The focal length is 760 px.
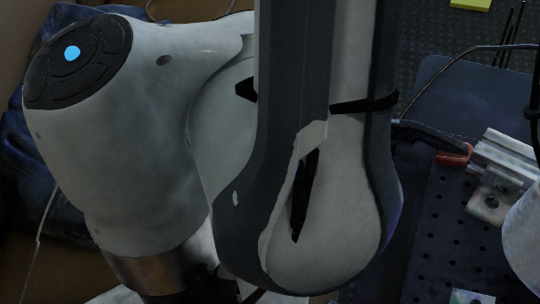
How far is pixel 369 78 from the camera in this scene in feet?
1.09

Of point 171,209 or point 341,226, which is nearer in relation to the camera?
point 341,226

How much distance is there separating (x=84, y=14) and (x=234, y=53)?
86.7cm

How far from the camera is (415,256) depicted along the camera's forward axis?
726 mm

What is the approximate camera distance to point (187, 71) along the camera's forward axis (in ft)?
1.37

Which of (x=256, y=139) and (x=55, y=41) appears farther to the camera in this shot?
(x=55, y=41)

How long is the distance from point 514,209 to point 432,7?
1.54 m

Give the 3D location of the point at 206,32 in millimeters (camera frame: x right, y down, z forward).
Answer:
(-36, -67, 430)

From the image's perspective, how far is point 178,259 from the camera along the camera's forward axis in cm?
47.8

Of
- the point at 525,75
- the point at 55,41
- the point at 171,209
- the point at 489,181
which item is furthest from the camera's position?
the point at 525,75

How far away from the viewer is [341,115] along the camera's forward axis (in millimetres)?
337

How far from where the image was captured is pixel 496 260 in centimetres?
72.5

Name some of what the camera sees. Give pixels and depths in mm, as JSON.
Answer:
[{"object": "cord", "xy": [513, 46], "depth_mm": 873}]

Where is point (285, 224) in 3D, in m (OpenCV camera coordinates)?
(0.007, 0.034, 0.360)

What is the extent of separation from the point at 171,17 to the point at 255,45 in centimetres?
113.3

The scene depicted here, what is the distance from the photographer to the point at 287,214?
35.8cm

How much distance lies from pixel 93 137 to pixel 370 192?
14.6cm

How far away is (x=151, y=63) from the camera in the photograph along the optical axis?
0.40 meters
